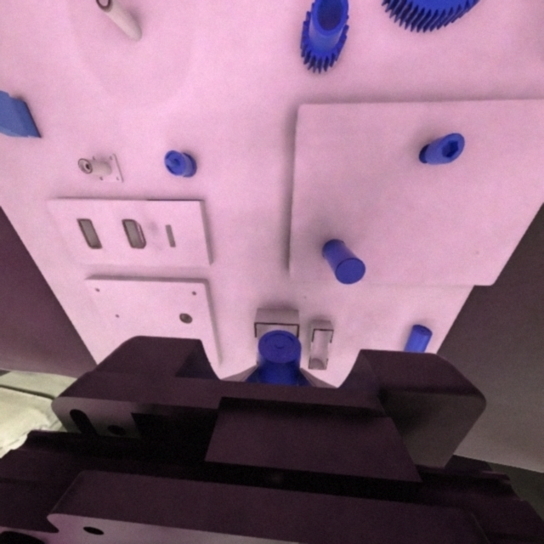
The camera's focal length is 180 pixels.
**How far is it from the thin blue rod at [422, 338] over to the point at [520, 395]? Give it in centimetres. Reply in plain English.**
I get 19.2 centimetres.

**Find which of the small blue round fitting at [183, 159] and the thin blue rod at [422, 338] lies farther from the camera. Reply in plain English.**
The thin blue rod is deeper.

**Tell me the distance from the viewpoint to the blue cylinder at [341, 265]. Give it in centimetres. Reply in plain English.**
Somewhere near 9.6 centimetres.

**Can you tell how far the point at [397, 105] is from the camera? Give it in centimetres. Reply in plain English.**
Somewhere near 9.4 centimetres.

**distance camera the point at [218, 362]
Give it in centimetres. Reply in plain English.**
Maybe 19.6 centimetres.

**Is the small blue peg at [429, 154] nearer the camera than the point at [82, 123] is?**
yes

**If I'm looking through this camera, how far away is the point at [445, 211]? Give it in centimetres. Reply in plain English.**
The depth is 11.4 centimetres.

